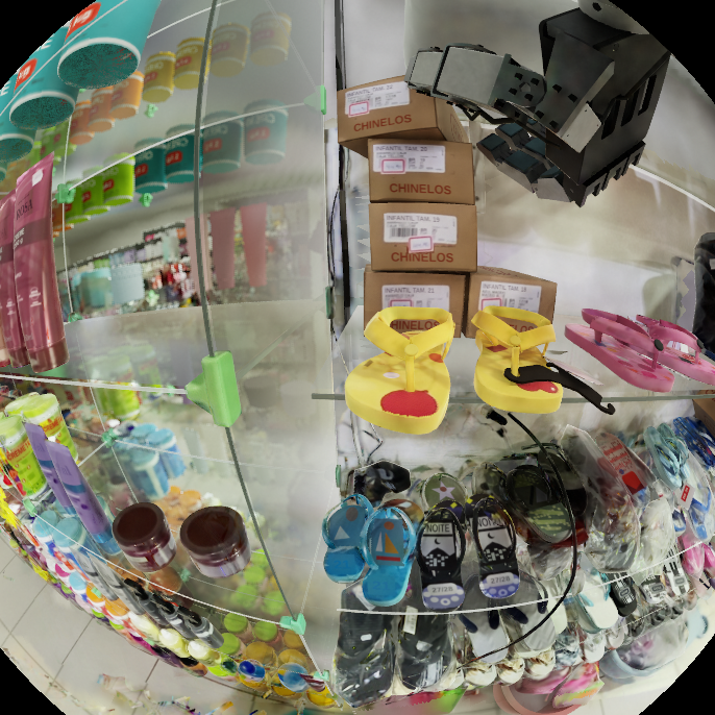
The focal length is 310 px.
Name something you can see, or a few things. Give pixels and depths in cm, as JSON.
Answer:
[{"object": "yellow sandal", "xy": [384, 397], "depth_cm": 15.1}, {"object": "pink shampoo tube", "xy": [40, 325], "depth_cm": 17.0}, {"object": "pink sandal", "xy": [633, 335], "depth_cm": 18.5}]

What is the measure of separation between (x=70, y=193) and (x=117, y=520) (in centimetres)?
66.4

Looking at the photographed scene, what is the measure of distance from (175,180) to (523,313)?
527 millimetres

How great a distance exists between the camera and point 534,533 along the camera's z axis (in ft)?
1.05

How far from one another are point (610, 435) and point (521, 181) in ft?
1.61

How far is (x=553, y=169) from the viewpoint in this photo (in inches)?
7.70

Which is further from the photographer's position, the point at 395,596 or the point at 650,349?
the point at 395,596

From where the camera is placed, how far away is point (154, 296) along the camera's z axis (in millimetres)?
458

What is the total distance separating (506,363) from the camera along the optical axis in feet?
0.63

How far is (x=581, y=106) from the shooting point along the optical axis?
0.07m

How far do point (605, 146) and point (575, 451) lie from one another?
1.396 feet

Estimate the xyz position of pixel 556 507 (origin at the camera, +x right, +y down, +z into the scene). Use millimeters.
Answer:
(277, 204, 332)

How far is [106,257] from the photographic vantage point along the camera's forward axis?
0.44 meters

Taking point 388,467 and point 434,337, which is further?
point 388,467

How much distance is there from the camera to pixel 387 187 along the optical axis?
244 millimetres

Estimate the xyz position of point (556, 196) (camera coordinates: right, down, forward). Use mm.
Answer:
(173, -142, 206)

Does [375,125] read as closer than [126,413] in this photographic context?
Yes

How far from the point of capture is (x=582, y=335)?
0.26 metres
